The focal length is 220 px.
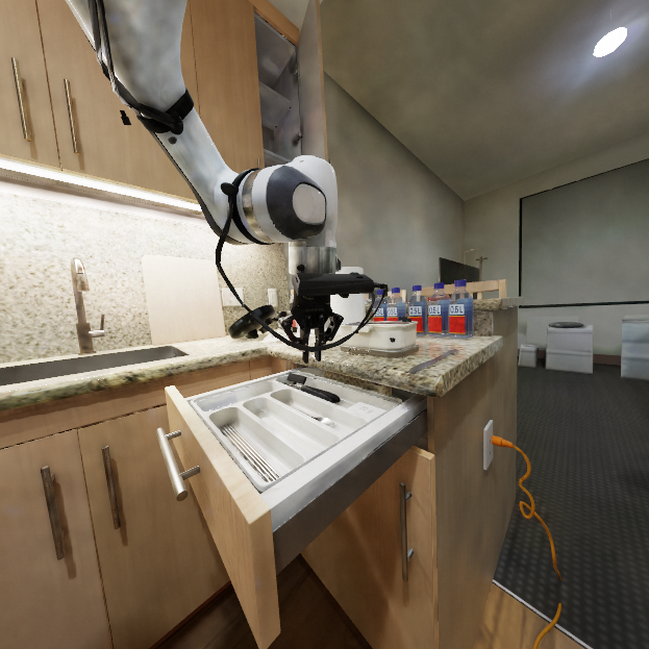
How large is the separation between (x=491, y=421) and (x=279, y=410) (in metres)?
0.654

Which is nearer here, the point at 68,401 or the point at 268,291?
the point at 68,401

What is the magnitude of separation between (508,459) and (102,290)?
1.838 meters

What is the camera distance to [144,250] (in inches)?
40.44

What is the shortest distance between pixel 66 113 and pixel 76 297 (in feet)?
1.897

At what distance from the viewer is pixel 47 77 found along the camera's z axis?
0.666 m

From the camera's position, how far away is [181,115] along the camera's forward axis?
26.2cm

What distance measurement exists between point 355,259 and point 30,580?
83.86 inches

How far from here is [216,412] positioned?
451 millimetres

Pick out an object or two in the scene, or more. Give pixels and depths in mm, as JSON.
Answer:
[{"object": "cutting board", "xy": [169, 291], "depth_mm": 1062}, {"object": "white cutlery tray", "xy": [272, 412], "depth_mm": 486}, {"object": "wooden drawer", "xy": [252, 530], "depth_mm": 172}]

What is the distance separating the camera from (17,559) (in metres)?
0.441

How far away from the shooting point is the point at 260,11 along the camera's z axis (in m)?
1.064

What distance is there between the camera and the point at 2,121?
0.613 meters

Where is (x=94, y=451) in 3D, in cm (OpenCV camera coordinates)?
(-52.5, 29.2, 51.0)

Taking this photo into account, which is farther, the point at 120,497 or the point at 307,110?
the point at 307,110

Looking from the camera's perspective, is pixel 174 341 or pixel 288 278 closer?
pixel 174 341

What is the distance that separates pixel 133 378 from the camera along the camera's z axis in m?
0.539

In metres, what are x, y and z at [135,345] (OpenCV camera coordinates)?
(-0.846, 0.096, 1.009)
